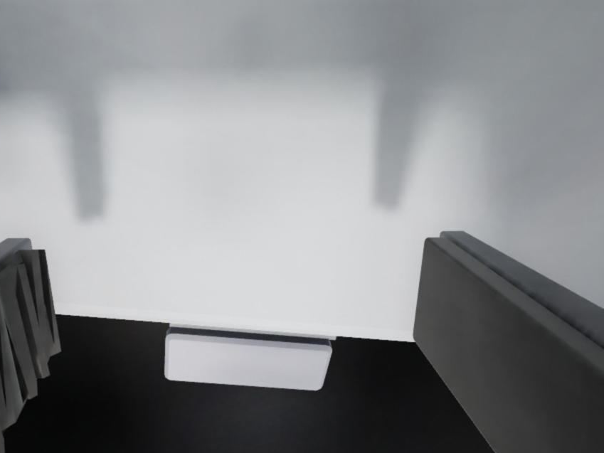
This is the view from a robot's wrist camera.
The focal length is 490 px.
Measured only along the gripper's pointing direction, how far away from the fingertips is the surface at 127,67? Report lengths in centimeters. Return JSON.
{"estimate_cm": 4.3}
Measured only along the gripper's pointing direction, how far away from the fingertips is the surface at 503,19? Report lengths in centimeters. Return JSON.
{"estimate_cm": 4.7}
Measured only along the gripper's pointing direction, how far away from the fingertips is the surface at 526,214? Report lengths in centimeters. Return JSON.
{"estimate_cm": 3.9}
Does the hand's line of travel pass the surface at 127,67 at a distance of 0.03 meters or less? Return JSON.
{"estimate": false}
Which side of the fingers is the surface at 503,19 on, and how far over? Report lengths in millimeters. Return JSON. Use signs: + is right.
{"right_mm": 62}
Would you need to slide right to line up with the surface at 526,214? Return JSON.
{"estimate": true}
